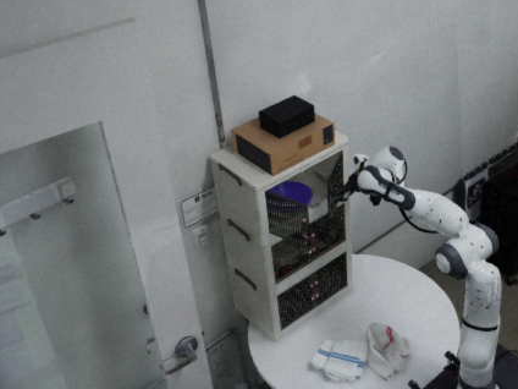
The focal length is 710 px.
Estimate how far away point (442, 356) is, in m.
2.894
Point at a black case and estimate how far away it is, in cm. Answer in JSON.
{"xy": [274, 115], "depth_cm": 261.3}
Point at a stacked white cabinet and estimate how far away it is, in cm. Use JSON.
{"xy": [314, 239], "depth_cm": 288.0}
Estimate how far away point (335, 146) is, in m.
2.743
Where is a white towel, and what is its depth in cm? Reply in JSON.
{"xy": [340, 354], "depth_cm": 286.7}
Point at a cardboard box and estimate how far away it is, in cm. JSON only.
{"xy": [299, 143], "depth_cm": 261.4}
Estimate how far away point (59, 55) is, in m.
1.907
